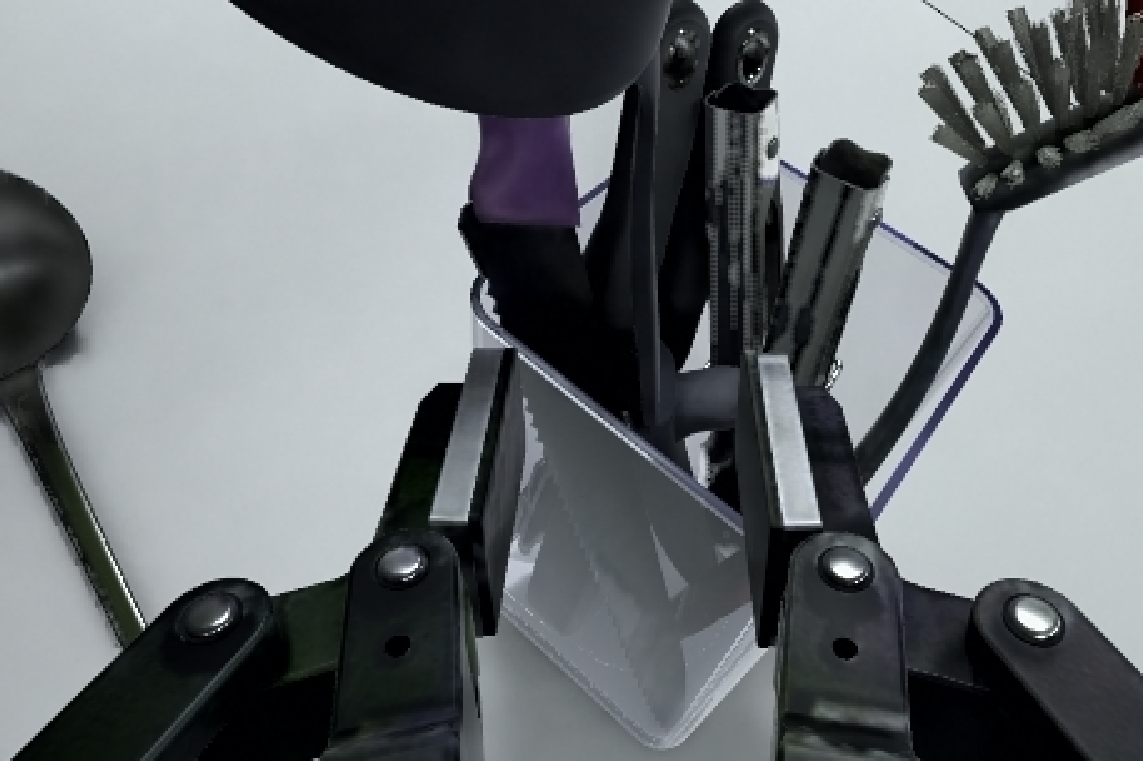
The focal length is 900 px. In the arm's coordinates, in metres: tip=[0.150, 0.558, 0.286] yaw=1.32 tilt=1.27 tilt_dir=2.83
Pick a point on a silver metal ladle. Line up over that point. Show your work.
Silver metal ladle: at (48, 279)
Where the gripper would land: (525, 749)
Offset right in the image ≈ -0.207 m
Offset up in the image ≈ 0.160 m
Image right, in the arm's axes = (cos(yaw), sin(yaw)) = (cos(1.32), sin(1.32)) = (0.248, 0.969)
Image up, in the arm's axes = (-sin(yaw), cos(yaw)) = (-0.969, 0.248)
Move = offset right * image right + offset up * image up = -0.207 * (0.248, 0.969) + 0.160 * (-0.969, 0.248) = (-0.206, -0.161) m
Target = tip + move = (0.150, 0.558) + (-0.206, -0.161) = (-0.056, 0.397) m
Length of the move = sqrt((-0.206)^2 + (-0.161)^2) = 0.261 m
Already lined up (within 0.02 m)? 0.261 >= 0.02, so no
